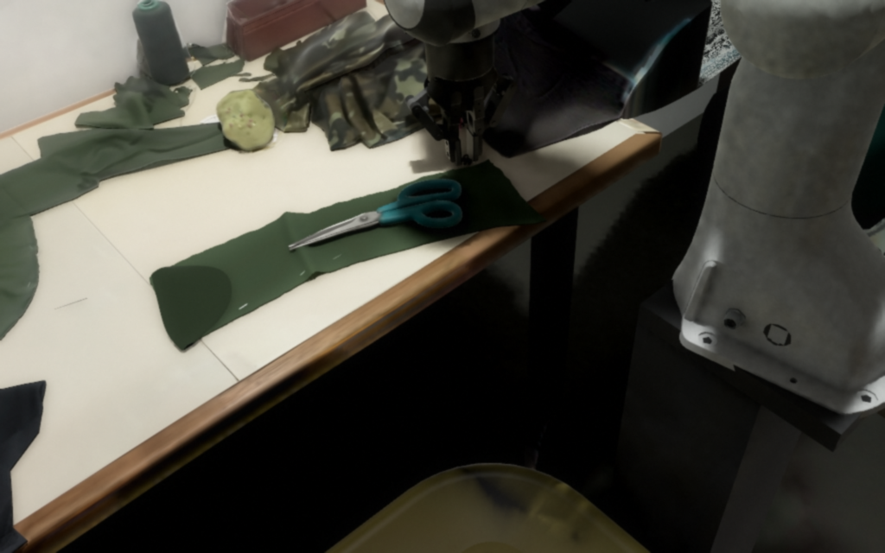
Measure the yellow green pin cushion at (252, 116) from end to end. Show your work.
Physical size ~ 6.6 cm
Endpoints: (222, 127), (271, 110)
Size in the image = sqrt((271 - 222)**2 + (127 - 110)**2) = 52 px
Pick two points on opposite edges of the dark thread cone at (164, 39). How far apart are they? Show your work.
Physical size ~ 5.6 cm
Endpoints: (142, 47), (181, 34)
Size in the image = sqrt((181 - 142)**2 + (47 - 34)**2) = 41 px
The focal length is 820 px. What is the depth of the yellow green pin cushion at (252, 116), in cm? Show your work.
Depth = focal length * physical size / size in the image = 820 * 6.6 / 52 = 104.1 cm
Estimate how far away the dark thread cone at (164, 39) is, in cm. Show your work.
Depth = focal length * physical size / size in the image = 820 * 5.6 / 41 = 112.0 cm
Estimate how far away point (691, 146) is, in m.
2.273
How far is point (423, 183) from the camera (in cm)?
93.6
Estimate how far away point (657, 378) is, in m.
0.828
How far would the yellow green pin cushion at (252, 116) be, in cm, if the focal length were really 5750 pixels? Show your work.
Depth = focal length * physical size / size in the image = 5750 * 6.6 / 52 = 729.8 cm
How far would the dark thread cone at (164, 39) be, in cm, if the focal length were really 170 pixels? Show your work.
Depth = focal length * physical size / size in the image = 170 * 5.6 / 41 = 23.2 cm
